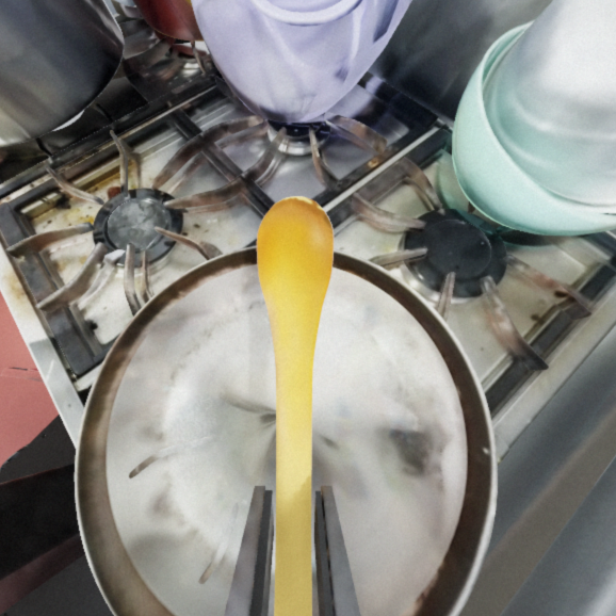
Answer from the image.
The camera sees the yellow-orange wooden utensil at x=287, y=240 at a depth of 148 millimeters.
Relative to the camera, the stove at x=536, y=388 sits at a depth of 233 millimeters.
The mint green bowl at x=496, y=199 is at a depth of 215 millimeters.
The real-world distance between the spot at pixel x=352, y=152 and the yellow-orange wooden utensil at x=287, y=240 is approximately 272 millimeters.
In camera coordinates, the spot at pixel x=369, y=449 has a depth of 192 millimeters.
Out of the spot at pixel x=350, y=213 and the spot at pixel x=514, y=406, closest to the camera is the spot at pixel x=514, y=406.
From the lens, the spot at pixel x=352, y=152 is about 348 millimeters away.
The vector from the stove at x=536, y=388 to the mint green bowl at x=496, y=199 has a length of 165 millimeters.
